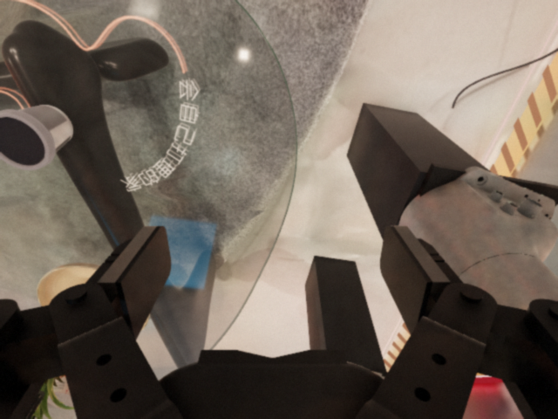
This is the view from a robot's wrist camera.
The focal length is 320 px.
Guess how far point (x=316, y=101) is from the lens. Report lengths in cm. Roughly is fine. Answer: 78
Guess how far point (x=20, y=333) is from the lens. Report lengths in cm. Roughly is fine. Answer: 8
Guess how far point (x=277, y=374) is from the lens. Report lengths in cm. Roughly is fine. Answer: 6
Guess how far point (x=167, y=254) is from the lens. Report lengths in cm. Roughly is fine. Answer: 13
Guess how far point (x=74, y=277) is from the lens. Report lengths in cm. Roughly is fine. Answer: 57
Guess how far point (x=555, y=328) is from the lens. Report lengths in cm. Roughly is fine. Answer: 7
